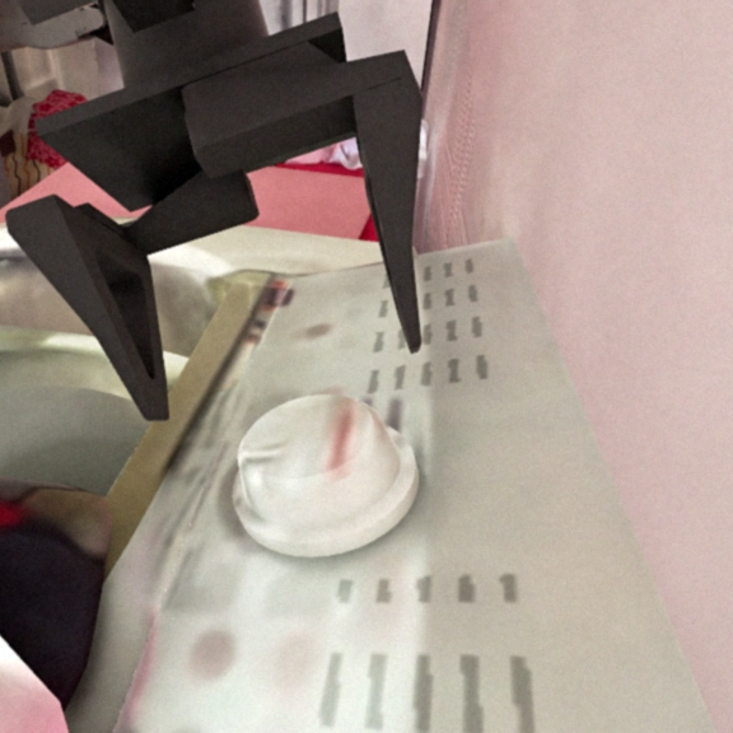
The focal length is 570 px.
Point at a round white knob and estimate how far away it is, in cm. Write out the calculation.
Location: (284, 482)
Edge pixels: (235, 475), (418, 475)
Span in pixels = 418 - 235 = 183 px
Real span ≈ 6.6 cm
Distance = focal length × real span / span in pixels = 570 × 6.6 / 183 = 20.6 cm
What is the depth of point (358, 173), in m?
0.967
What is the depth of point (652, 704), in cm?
13.4
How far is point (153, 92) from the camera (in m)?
0.179
